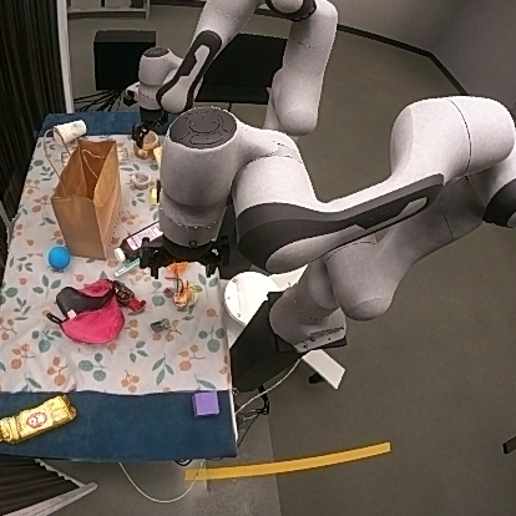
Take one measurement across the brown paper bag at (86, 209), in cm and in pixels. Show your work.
Physical size ≈ 31.9 cm
Edge pixels: (79, 139), (91, 259)
Size in the image = sqrt((91 - 79)^2 + (259 - 139)^2) = 121 px
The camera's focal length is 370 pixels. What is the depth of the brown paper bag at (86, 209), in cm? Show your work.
Distance = focal length * physical size / size in the image = 370 * 31.9 / 121 = 97.5 cm
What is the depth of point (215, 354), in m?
0.90
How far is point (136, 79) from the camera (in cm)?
246.1
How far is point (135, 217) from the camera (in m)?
1.08
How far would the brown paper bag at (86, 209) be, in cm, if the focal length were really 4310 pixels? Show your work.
Distance = focal length * physical size / size in the image = 4310 * 31.9 / 121 = 1136.3 cm
